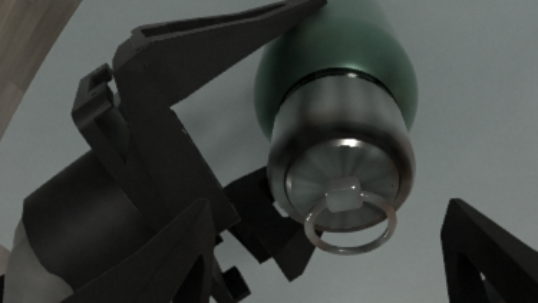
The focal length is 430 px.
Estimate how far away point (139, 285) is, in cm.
6.6
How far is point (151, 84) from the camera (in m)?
0.119
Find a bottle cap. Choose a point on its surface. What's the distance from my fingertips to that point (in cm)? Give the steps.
Where the fingertips would meet: pixel (330, 216), depth ≈ 11.4 cm
Bottle cap: pixel (346, 171), depth ≈ 11.6 cm
Ahead = object depth − fingertip depth = 11.6 − 11.4 = 0.2 cm
Right of the fingertips ≈ 0.4 cm
Down from the fingertips ≈ -1.2 cm
Total distance = √(ahead² + right² + down²) = √(0.2² + 0.4² + (-1.2)²) = 1.3 cm
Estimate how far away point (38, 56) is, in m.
1.054
